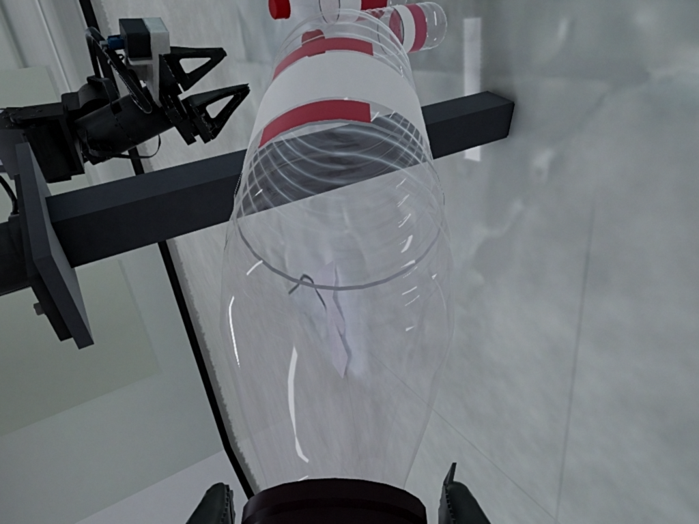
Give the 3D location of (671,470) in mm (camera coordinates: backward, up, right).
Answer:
(-629, -269, 415)

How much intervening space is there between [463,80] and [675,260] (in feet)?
1.24

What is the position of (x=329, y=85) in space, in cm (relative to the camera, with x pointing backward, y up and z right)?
(-14.6, 5.3, -0.6)

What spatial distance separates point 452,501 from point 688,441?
66.7 centimetres

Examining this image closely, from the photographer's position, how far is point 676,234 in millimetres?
526

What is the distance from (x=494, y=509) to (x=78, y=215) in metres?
1.01

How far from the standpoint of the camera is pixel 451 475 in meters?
0.09

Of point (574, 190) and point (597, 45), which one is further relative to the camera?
point (574, 190)

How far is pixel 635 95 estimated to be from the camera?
516 millimetres

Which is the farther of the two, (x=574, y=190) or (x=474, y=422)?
(x=474, y=422)

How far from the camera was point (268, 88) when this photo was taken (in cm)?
17.3

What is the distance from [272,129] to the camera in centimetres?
13.8

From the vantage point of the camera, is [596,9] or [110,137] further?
[110,137]

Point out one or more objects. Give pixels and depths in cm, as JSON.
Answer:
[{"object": "empty bottle", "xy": [343, 257], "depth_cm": 9.8}]

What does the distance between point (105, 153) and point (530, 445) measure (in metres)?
0.82

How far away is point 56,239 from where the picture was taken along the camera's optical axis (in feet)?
1.38

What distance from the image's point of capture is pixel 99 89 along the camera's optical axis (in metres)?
0.64

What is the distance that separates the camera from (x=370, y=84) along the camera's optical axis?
14.9 centimetres
